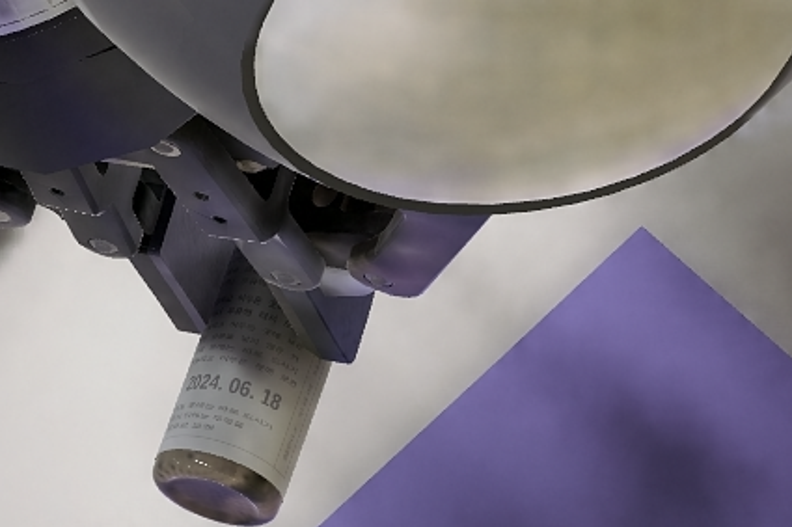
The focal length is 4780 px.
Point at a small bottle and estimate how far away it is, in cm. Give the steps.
Pixel: (274, 386)
Edges: (188, 369), (312, 415)
Apparent span = √((312 - 188)² + (415 - 369)²) = 132 px
Actual span ≈ 2.4 cm
Depth = focal length · actual span / apparent span = 4780 · 2.4 / 132 = 86.9 cm
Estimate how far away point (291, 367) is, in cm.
84.6
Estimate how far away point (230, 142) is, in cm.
76.8
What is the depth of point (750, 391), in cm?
96.2
